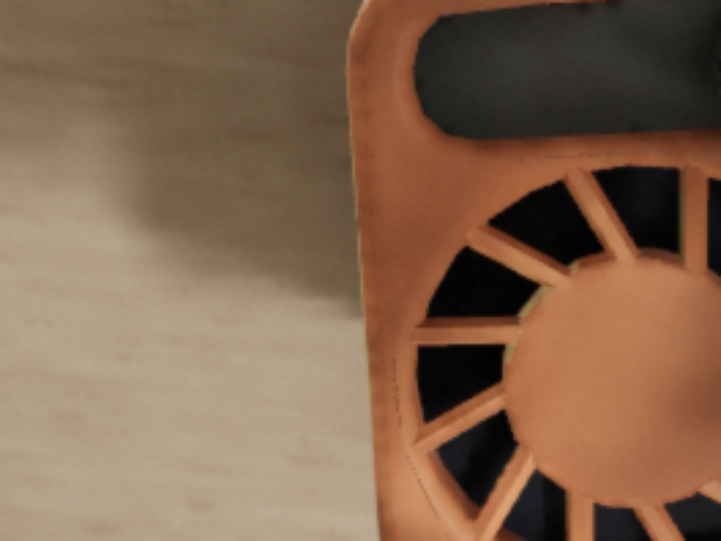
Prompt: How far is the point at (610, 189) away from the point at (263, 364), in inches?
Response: 4.2 inches

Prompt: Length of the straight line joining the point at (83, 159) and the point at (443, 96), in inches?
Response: 4.3 inches

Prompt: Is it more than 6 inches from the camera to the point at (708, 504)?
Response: yes

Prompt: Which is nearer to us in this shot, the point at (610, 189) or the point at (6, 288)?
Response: the point at (610, 189)

